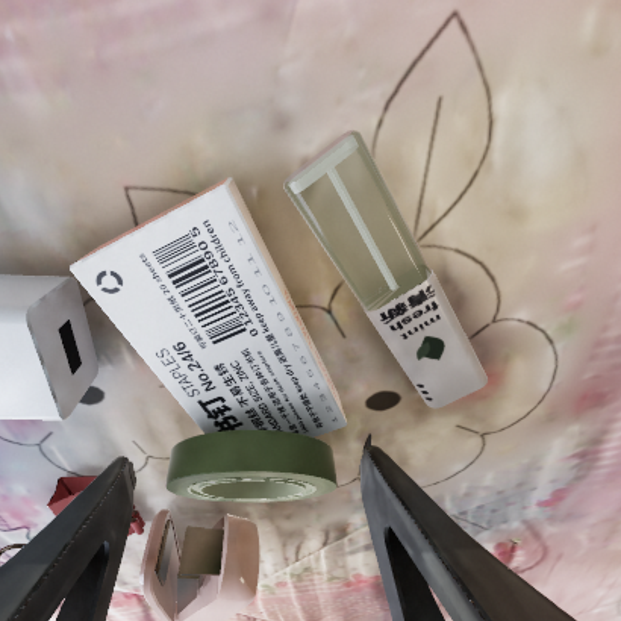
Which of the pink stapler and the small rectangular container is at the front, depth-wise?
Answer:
I'd say the small rectangular container.
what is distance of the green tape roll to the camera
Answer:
The depth is 8 cm.
